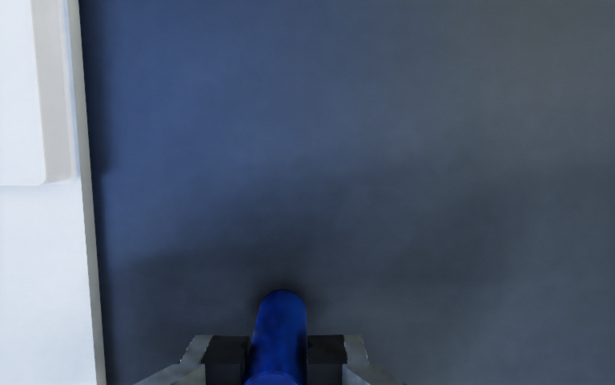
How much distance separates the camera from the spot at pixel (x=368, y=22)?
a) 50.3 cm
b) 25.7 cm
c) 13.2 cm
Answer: c) 13.2 cm
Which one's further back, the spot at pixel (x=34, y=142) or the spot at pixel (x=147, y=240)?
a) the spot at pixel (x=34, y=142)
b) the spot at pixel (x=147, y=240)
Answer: b) the spot at pixel (x=147, y=240)
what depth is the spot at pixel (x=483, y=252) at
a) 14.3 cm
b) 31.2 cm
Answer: a) 14.3 cm
